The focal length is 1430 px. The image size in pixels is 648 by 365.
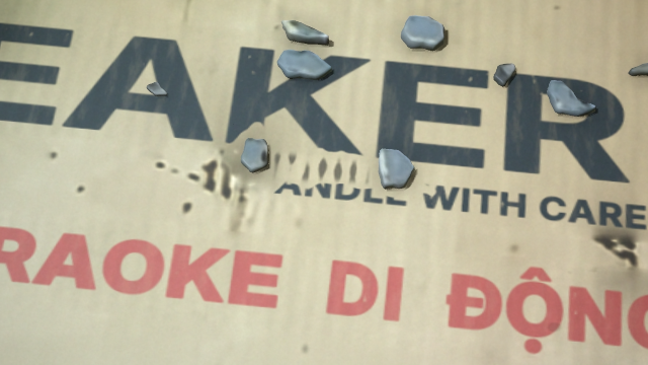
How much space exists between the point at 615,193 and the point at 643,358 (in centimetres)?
7.0

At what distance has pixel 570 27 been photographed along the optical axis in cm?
60.5

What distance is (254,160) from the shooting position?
0.566 metres

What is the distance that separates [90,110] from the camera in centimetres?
57.9

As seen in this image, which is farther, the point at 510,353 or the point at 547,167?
the point at 547,167

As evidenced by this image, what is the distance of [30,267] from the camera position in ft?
1.787

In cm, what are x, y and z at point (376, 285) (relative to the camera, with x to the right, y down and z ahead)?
(2.0, 3.9, 54.4)

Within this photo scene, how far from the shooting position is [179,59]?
0.592 metres

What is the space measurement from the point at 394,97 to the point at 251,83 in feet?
0.194

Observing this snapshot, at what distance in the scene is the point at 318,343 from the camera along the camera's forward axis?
53.2 cm

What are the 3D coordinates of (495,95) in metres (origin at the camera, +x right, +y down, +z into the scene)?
(0.071, -0.036, 0.587)

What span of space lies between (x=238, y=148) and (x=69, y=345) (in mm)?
104

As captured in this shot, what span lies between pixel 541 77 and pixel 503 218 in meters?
0.069

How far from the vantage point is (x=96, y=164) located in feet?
1.861

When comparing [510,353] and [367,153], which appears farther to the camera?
[367,153]

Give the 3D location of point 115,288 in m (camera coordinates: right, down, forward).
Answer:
(-0.079, 0.040, 0.541)

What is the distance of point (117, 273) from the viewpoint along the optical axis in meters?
0.544

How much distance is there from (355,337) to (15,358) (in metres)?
0.126

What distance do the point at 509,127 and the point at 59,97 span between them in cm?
18.4

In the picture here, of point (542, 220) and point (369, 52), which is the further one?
point (369, 52)

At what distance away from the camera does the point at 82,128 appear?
0.575 m
